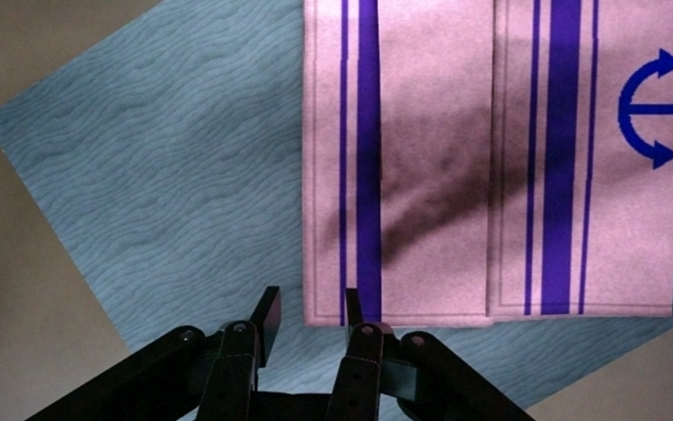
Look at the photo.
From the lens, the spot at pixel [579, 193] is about 7 in away.
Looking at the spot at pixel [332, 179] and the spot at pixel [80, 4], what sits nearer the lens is the spot at pixel [332, 179].
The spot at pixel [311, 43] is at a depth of 7 in.
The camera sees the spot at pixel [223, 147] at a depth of 8 in.
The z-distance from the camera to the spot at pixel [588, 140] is 7 in.
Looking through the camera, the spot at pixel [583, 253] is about 7 in away.
